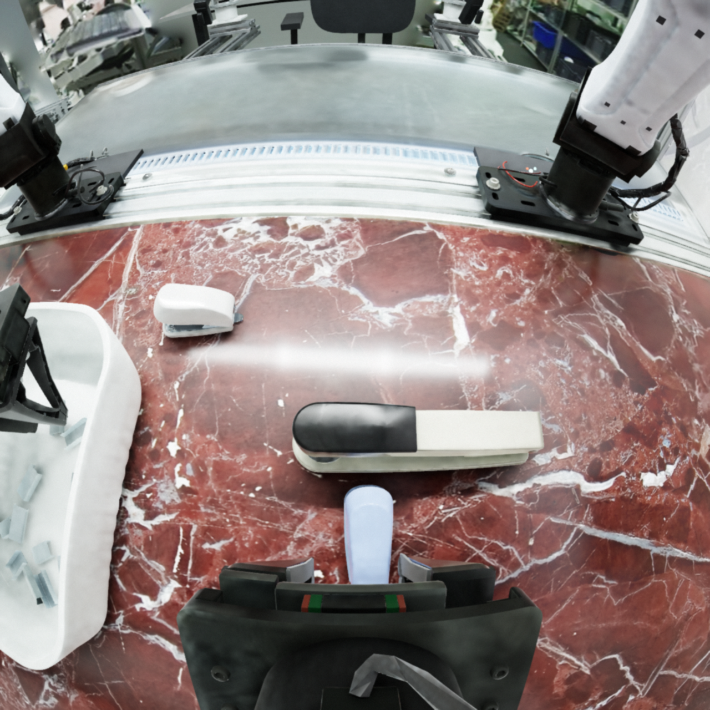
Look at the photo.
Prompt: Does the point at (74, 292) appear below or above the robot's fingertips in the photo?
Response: above

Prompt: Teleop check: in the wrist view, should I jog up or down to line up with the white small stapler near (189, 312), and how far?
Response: up 14.8 centimeters

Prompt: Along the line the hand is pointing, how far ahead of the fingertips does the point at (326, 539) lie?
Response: 3.1 centimeters

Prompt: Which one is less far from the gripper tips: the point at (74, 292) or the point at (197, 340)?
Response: the point at (197, 340)

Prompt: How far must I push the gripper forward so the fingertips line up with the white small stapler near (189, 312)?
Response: 4.7 centimeters

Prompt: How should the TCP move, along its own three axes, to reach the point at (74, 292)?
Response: left 28.1 centimeters / up 18.6 centimeters / forward 9.1 centimeters

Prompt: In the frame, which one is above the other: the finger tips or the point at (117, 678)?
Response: the finger tips

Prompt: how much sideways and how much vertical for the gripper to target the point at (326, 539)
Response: left 1.9 centimeters / up 0.4 centimeters

